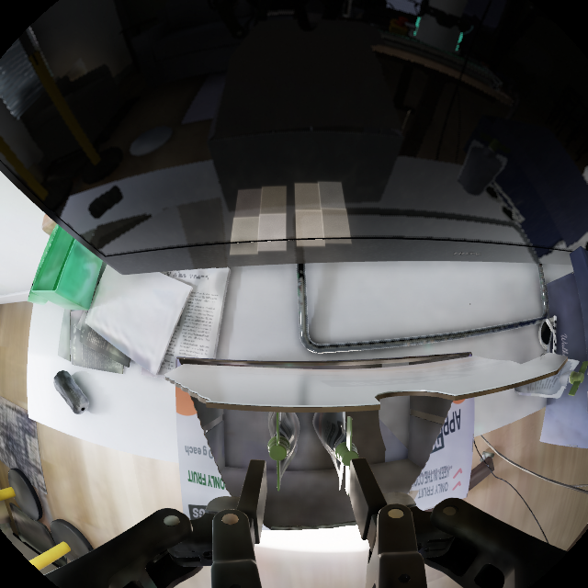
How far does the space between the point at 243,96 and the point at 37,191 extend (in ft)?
0.633

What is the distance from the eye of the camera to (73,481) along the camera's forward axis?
0.696m

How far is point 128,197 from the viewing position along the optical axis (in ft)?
0.557

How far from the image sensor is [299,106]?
116mm

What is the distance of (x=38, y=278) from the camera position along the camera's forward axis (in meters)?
0.251

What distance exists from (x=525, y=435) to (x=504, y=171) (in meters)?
1.397

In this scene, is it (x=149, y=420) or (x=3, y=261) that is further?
(x=3, y=261)

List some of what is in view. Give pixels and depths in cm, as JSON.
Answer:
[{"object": "pouch", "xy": [277, 448], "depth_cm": 16.1}]

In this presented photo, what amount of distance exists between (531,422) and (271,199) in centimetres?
151.9

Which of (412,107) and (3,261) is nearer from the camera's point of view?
(412,107)

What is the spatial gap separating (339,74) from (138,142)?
0.125 m

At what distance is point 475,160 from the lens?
144 mm

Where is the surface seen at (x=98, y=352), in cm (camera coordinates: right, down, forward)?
(-28.5, 8.5, 29.7)

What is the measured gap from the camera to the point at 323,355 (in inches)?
12.33

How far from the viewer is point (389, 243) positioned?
0.877 ft

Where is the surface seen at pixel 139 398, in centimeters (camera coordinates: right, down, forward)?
(-21.3, 14.3, 29.3)

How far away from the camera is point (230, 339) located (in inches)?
12.51

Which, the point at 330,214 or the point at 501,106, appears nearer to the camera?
the point at 501,106
